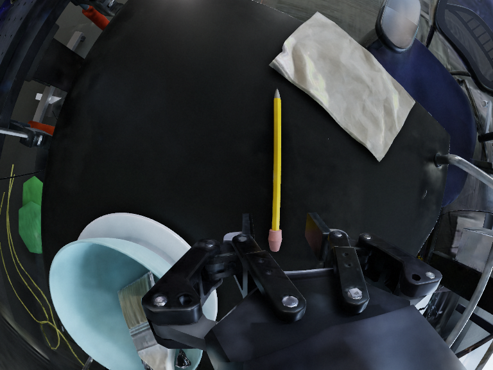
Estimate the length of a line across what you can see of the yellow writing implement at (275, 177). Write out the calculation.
Actual size: about 15.5 cm
Endpoints: (275, 93), (275, 251)
Apparent size = 251 - 93 = 158 px
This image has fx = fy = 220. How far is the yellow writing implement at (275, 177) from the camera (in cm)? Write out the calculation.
Distance = focal length * actual size / apparent size = 220 * 15.5 / 158 = 21.6 cm
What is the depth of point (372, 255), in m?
0.121
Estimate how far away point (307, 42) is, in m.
0.203
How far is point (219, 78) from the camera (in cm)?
21.0
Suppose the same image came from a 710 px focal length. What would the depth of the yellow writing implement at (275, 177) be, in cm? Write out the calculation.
Distance = focal length * actual size / apparent size = 710 * 15.5 / 158 = 69.7 cm
